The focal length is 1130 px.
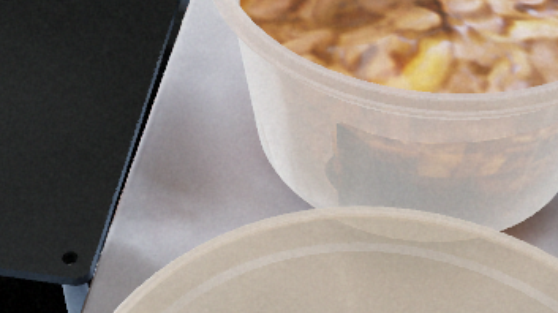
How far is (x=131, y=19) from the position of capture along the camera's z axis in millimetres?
1095

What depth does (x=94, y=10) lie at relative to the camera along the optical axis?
43.47 inches

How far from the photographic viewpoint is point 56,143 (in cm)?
97.9

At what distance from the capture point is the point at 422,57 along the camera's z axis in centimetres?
35.2

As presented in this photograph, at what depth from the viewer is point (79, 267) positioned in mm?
886

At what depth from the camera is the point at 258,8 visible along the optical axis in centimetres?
37.4

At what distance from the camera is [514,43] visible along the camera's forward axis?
1.177ft

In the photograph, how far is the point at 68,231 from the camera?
91.1 centimetres

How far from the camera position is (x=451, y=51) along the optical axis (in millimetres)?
354
